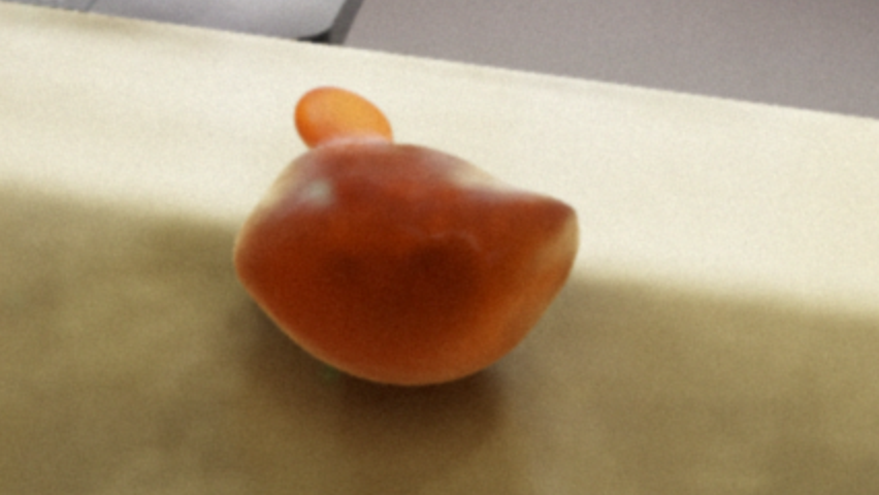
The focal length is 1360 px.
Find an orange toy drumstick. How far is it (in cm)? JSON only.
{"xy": [349, 217], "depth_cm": 16.8}
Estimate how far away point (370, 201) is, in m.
0.169
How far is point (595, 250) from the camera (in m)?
0.224
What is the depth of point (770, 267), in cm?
22.5
